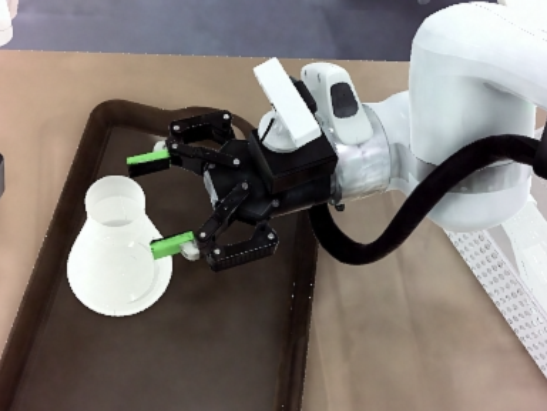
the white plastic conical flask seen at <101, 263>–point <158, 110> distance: 0.243 m
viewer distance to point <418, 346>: 0.642 m
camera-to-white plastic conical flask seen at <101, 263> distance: 0.500 m
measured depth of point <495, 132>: 0.410 m
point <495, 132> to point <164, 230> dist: 0.371 m
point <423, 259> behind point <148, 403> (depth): 0.144 m
